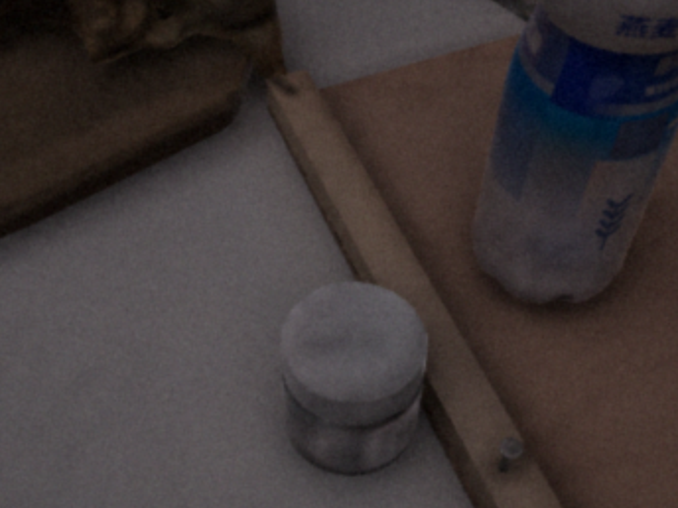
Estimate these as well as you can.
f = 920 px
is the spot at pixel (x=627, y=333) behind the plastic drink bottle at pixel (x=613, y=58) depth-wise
yes

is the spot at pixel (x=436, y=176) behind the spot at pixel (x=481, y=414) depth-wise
yes

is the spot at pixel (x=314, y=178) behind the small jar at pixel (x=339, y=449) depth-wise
yes

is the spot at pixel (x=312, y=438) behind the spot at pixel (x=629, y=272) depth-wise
no

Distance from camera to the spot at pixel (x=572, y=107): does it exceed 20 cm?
yes

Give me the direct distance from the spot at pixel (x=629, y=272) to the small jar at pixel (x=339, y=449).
15.6 cm

